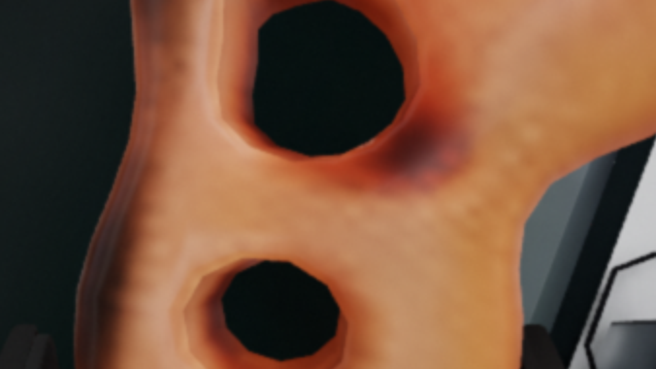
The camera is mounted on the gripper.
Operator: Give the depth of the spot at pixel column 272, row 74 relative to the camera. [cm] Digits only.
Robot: 40.7
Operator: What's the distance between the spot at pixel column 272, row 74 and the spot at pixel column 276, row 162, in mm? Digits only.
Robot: 296
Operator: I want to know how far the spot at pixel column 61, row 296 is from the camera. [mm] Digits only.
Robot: 408
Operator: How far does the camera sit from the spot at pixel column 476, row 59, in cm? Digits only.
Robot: 10.9
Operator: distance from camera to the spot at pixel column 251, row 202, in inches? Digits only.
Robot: 4.6
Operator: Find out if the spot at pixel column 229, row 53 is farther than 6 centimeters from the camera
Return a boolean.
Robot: true
